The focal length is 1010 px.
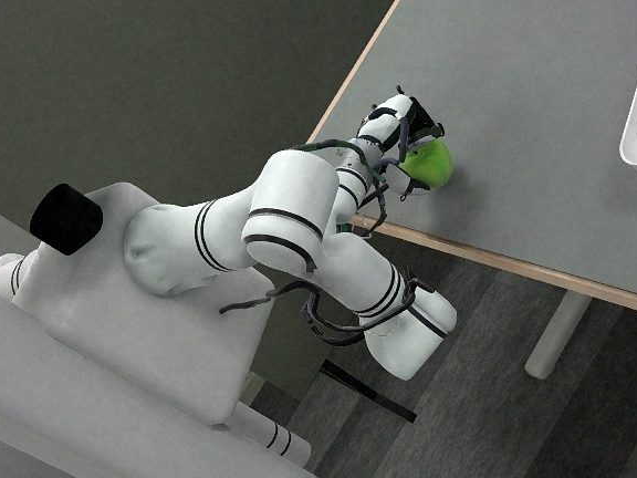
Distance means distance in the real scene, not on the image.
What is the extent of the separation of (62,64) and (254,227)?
1.199m

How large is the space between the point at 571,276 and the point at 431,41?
708 millimetres

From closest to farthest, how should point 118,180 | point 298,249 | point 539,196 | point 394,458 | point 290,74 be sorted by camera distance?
point 298,249, point 539,196, point 118,180, point 290,74, point 394,458

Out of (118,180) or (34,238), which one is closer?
(118,180)

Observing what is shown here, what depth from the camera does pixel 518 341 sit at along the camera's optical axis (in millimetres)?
2428

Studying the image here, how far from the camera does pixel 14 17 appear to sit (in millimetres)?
2007

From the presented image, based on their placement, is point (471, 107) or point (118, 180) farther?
point (118, 180)

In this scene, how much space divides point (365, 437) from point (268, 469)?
1.316 metres

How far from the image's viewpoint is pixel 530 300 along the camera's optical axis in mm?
2472

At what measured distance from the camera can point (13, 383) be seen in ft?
3.691

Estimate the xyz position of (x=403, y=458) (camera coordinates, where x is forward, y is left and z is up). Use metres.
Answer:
(2.492, -0.209, -0.541)

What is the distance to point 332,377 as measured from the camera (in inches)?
110.98

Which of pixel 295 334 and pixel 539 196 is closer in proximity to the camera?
pixel 539 196

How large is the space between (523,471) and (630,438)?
0.856 feet

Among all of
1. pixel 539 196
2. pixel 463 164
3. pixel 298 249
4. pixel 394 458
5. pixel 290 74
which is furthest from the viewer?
pixel 394 458

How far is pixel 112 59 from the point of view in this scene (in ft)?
6.964

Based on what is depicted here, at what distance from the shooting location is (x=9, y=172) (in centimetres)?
205.5

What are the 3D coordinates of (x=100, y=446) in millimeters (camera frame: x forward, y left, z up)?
(1186, 256, -243)

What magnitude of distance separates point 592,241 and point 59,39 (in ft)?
4.012

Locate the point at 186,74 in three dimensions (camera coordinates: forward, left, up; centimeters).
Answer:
(221.4, 28.9, 35.9)

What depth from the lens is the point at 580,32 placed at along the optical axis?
5.174ft

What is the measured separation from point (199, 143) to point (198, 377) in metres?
1.092

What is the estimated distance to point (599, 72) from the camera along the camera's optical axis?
1492 millimetres
